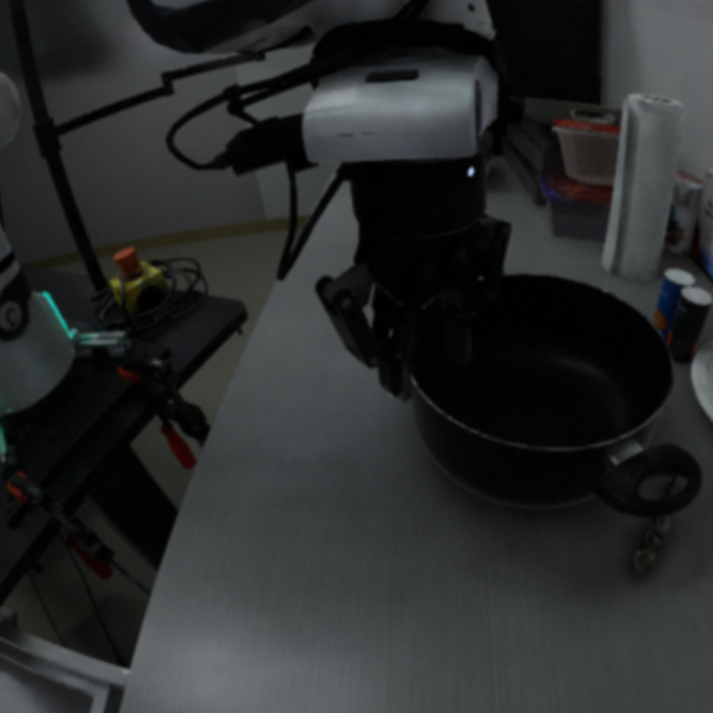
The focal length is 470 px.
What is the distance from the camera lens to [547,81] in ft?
3.466

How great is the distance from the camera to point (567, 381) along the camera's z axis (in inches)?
19.06

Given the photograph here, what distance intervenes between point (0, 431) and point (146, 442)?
144.0cm

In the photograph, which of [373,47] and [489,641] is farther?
[489,641]

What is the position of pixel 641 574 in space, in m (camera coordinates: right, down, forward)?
(0.222, 0.176, 0.297)

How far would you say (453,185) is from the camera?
0.211 metres

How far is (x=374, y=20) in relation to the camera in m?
0.155

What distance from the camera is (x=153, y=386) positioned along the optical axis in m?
0.548

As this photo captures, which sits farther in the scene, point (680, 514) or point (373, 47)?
point (680, 514)

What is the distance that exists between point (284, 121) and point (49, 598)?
5.769 feet

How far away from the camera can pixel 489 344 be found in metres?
0.526

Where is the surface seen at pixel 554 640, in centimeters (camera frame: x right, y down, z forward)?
(14.1, 21.2, 28.2)

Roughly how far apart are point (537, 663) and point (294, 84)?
38.5cm

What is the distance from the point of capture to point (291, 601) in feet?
1.129

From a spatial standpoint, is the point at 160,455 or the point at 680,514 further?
the point at 160,455

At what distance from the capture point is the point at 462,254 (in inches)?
10.24

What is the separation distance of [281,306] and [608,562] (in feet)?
1.800
